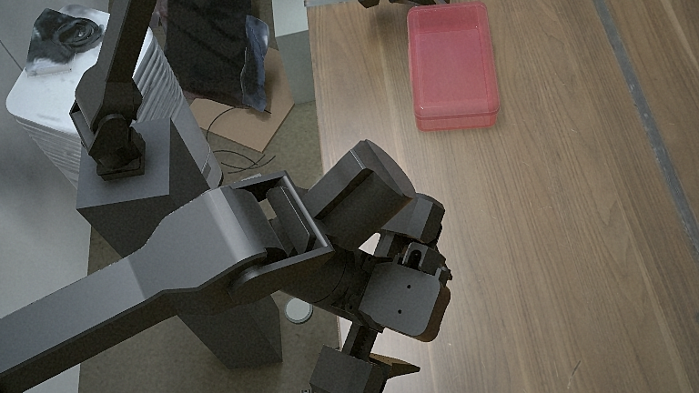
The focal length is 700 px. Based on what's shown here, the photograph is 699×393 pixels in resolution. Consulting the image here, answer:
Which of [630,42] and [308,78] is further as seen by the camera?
[308,78]

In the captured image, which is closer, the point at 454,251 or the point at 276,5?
the point at 454,251

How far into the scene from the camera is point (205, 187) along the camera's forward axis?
48.96 inches

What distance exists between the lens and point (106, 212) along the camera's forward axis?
3.421 ft

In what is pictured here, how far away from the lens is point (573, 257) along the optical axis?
0.901m

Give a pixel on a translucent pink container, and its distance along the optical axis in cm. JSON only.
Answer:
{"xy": [445, 34], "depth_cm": 103.3}

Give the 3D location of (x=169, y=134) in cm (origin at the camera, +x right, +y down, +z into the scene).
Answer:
(-27.6, -9.6, 107.3)

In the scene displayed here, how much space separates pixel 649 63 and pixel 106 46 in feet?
2.523

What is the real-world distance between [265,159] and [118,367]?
0.709 metres

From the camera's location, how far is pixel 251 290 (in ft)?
1.497

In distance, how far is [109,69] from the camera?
889 mm

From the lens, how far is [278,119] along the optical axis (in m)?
2.134

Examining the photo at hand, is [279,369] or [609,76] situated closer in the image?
[609,76]

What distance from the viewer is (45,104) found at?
4.888ft

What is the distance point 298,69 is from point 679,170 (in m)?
1.283

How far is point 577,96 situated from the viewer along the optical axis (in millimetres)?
1022

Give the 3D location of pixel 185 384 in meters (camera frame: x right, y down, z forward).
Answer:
(-0.417, 0.477, 1.772)

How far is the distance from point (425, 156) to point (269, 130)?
117.9 cm
